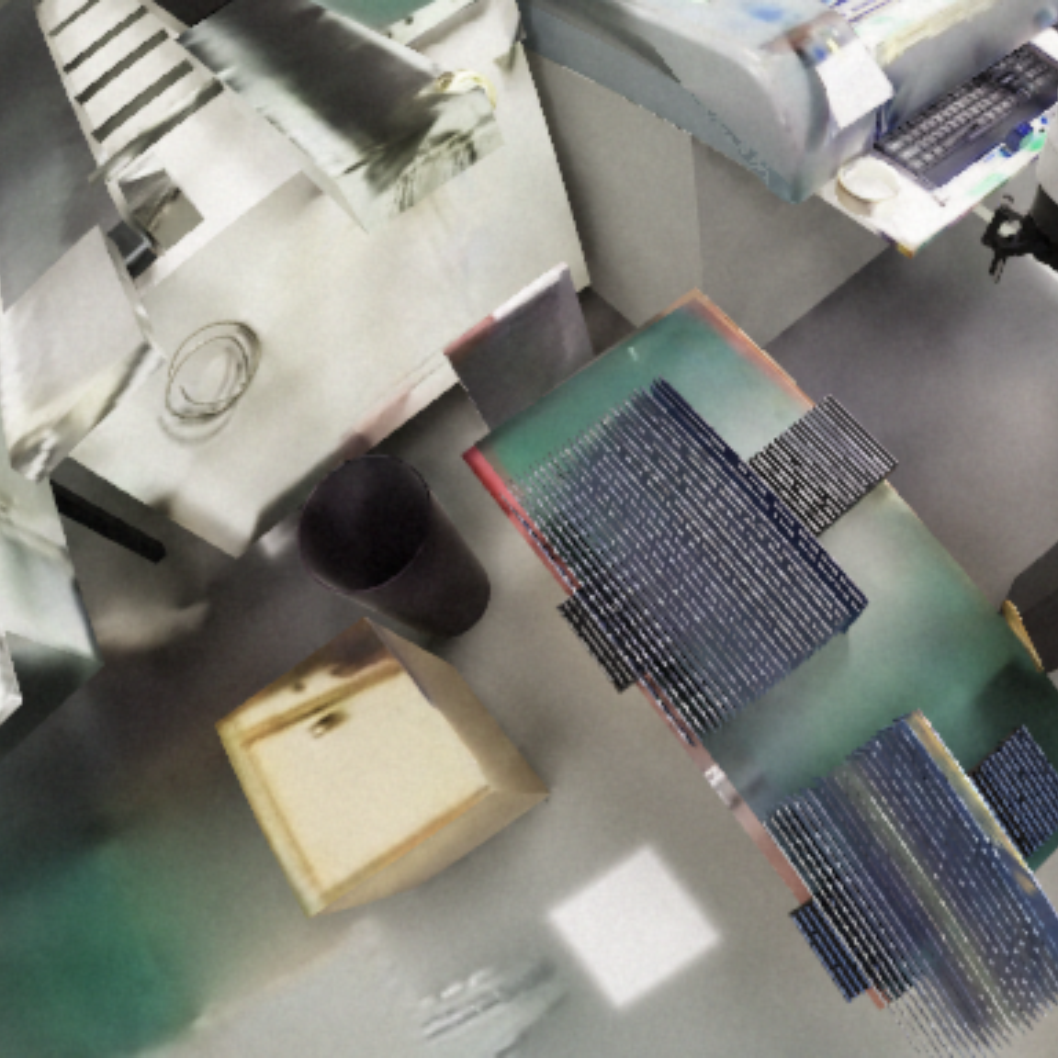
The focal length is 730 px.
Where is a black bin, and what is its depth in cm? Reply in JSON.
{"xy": [420, 566], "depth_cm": 108.7}
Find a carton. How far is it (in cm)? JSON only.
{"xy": [329, 756], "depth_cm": 99.1}
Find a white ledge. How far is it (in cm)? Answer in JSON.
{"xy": [929, 219], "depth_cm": 71.2}
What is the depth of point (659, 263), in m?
1.17
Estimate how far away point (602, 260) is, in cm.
138.5
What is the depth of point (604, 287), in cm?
148.4
